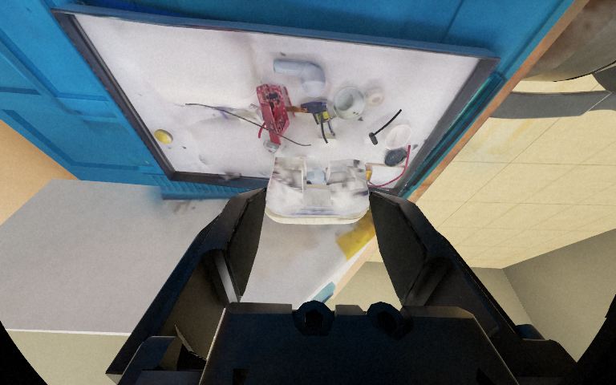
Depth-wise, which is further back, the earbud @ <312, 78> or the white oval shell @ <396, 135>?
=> That would be the white oval shell.
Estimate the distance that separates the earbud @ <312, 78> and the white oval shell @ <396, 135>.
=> It comes to 66mm.
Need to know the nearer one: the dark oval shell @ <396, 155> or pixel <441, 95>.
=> Pixel <441, 95> is nearer.
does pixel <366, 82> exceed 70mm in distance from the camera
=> Yep.
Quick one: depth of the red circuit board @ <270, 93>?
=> 103mm or so.
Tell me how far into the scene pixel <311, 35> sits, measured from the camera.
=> Estimated at 81mm.
